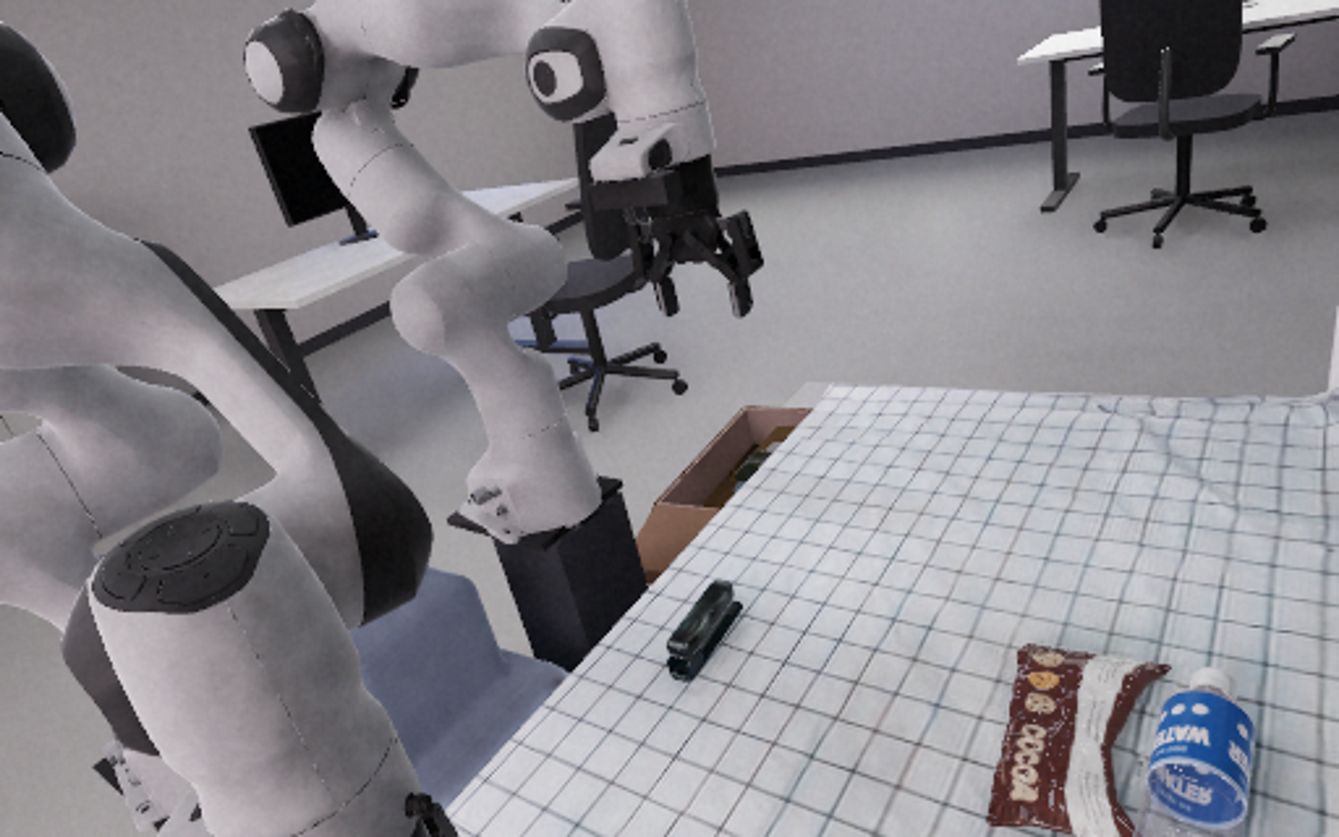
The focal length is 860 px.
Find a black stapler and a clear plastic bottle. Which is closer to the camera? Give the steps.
Black stapler: pixel (707, 618), depth ≈ 87.1 cm
Clear plastic bottle: pixel (1193, 757), depth ≈ 59.1 cm
Depths: 59.1 < 87.1
Closer: clear plastic bottle
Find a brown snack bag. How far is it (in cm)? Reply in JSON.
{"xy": [1052, 717], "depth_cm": 69.7}
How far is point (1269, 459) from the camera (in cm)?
97.3
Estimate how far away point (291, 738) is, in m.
0.360
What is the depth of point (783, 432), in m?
1.760
